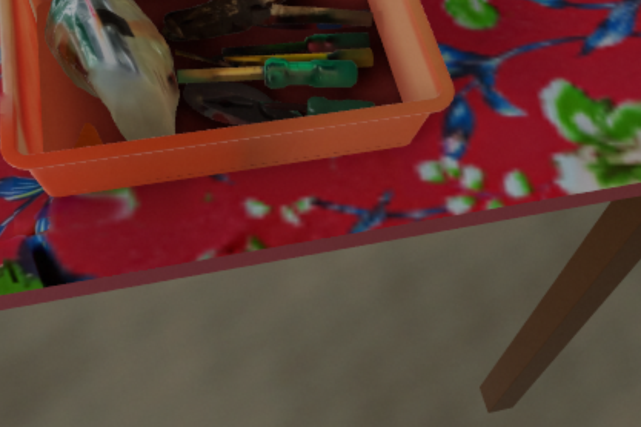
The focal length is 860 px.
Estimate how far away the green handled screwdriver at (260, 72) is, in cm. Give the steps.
True size ≈ 13.0 cm
Edges: (177, 72), (358, 72)
Size in the image = 358 − 177 = 181 px
Distance from the camera = focal length × true size / size in the image = 860 × 13.0 / 181 = 61.8 cm
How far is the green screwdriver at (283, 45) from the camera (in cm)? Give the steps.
True size ≈ 11.2 cm
Edges: (221, 48), (370, 41)
Size in the image = √((370 − 221)² + (48 − 41)²) = 149 px
Distance from the camera = focal length × true size / size in the image = 860 × 11.2 / 149 = 64.6 cm
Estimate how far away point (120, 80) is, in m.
0.569
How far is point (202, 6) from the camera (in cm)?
65.1
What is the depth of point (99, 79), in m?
0.564
